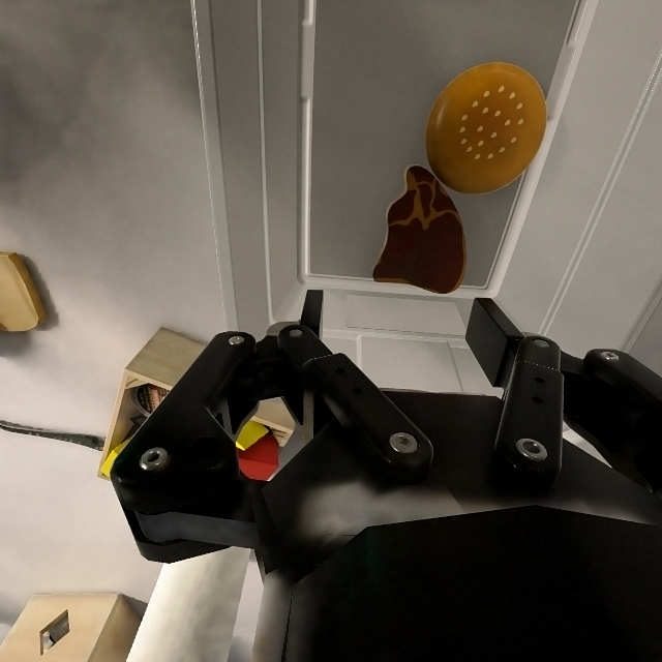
the brown toy steak at (433, 249) camera depth = 25.6 cm
camera distance the cake server at (95, 443) minus point (33, 125) = 14.4 cm
point (520, 626) camera depth = 3.1 cm
point (262, 459) z-depth = 27.8 cm
point (377, 407) or the toy burger bun at (494, 141) nearer camera = point (377, 407)
spatial distance the toy burger bun at (494, 141) to the cake server at (95, 443) = 44.5 cm
